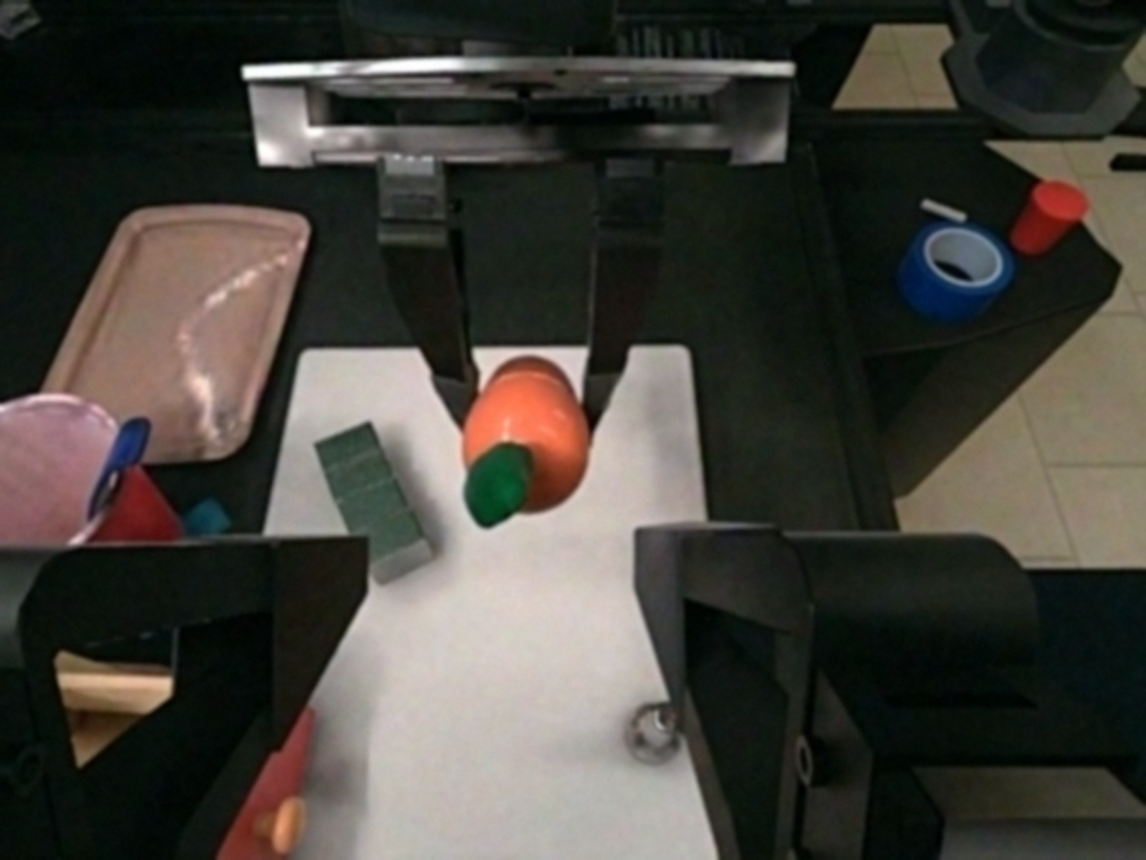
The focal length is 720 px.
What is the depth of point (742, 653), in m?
0.112
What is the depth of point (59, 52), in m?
0.687
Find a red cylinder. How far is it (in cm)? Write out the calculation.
Pixel: (1048, 208)
Edges: (1029, 196), (1061, 233)
Apparent size = √((1061 - 1029)² + (233 - 196)²) = 49 px
Actual size ≈ 5.5 cm
Distance from the camera = focal length × actual size / apparent size = 720 × 5.5 / 49 = 80.8 cm
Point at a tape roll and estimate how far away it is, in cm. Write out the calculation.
Pixel: (982, 264)
Edges: (928, 314), (981, 228)
Apparent size = √((981 - 928)² + (314 - 228)²) = 101 px
Actual size ≈ 11.1 cm
Distance from the camera = focal length × actual size / apparent size = 720 × 11.1 / 101 = 79.1 cm
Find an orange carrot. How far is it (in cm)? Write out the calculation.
Pixel: (541, 429)
Edges: (462, 455), (585, 418)
Apparent size = √((585 - 462)² + (455 - 418)²) = 128 px
Actual size ≈ 3.8 cm
Distance from the camera = focal length × actual size / apparent size = 720 × 3.8 / 128 = 21.4 cm
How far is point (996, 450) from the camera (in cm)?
133.4
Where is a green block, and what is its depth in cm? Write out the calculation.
Pixel: (378, 466)
Edges: (329, 489), (390, 463)
Apparent size = √((390 - 329)² + (489 - 463)²) = 66 px
Actual size ≈ 3.7 cm
Distance from the camera = focal length × actual size / apparent size = 720 × 3.7 / 66 = 40.4 cm
